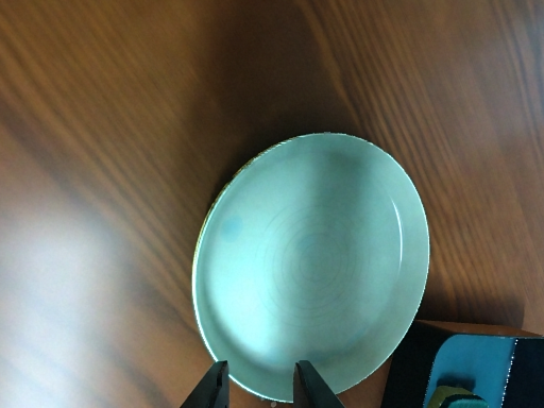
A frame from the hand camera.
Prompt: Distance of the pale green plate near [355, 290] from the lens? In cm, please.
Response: 23.4 cm.

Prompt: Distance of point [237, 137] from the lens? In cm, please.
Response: 19.9 cm.

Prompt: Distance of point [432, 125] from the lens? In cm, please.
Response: 26.4 cm.

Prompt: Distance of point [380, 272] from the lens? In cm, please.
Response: 24.2 cm.

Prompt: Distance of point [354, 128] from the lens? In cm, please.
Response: 23.3 cm.

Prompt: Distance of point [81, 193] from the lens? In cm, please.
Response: 16.8 cm.

